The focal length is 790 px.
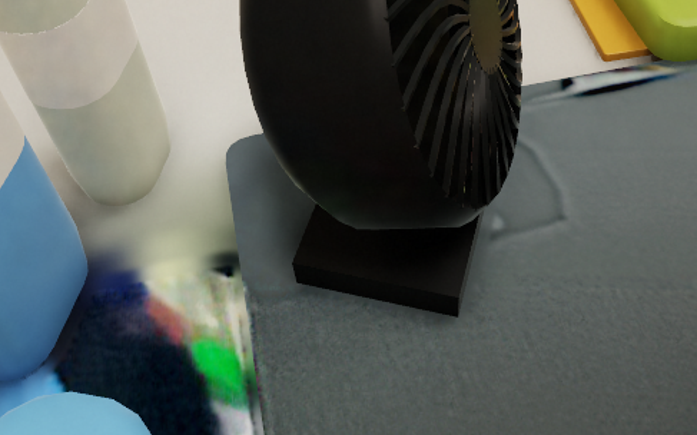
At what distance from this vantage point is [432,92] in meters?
0.20

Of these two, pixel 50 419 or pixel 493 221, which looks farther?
pixel 493 221

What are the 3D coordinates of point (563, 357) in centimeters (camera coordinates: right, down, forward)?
(6.6, 4.3, 25.1)

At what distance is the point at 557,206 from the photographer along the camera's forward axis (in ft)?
0.94

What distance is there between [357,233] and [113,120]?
94mm

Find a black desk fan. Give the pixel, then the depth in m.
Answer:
(377, 29), 0.185 m

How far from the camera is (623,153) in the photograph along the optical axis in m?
0.30

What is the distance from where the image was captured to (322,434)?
241 millimetres

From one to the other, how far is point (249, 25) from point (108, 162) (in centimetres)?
11.0

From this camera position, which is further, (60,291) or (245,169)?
(245,169)

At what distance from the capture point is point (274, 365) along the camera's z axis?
257 millimetres

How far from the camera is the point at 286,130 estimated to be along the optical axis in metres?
0.20

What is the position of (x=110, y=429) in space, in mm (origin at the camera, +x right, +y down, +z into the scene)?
(-57, 51, 189)

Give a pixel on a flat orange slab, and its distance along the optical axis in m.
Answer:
[604, 36], 0.338 m

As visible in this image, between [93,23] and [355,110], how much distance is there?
0.11 meters

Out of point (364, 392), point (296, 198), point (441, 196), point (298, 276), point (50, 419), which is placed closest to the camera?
point (50, 419)

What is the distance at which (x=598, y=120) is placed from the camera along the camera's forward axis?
310mm

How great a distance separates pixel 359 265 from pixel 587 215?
0.275 ft

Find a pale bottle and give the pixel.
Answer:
(70,9)

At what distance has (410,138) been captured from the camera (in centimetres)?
19.5
